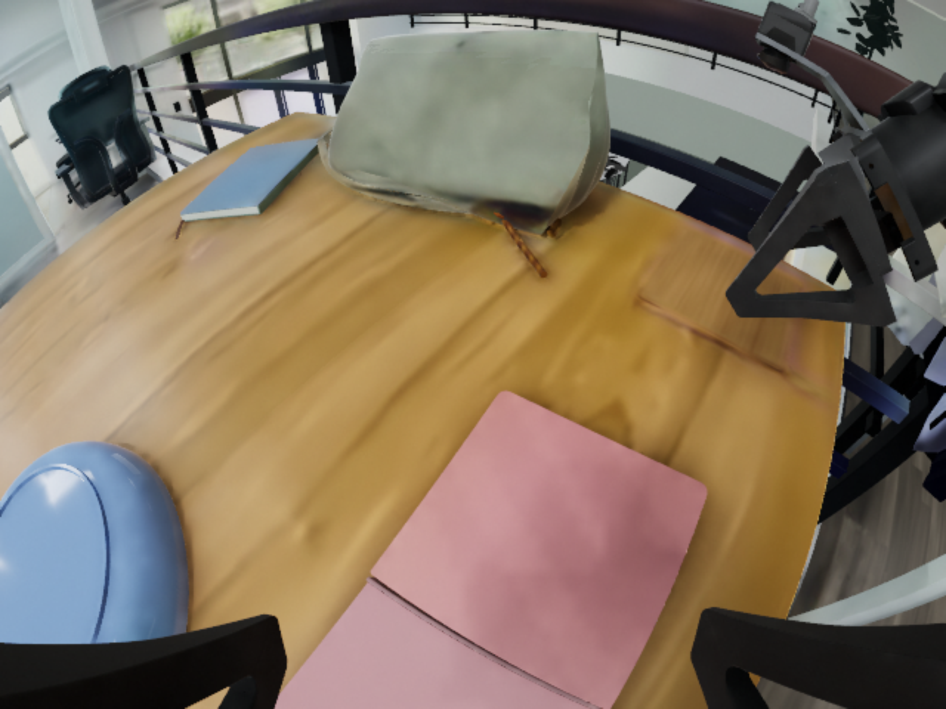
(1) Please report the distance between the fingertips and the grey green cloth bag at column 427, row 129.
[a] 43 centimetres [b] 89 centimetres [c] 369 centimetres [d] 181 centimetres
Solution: [a]
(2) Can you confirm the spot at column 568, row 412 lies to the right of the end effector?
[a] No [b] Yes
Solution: [b]
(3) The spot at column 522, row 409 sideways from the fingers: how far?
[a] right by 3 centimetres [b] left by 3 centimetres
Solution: [a]
